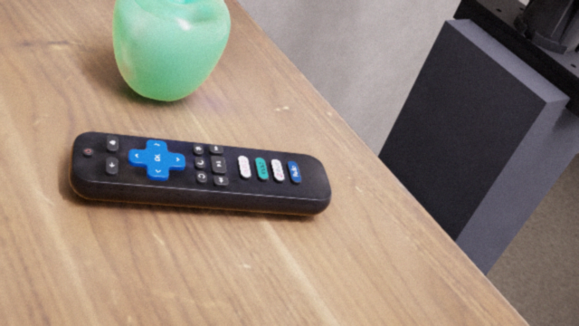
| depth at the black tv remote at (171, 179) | 33.0 centimeters |
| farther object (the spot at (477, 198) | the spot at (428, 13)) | the spot at (428, 13) |
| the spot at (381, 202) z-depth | 39.9 centimeters |
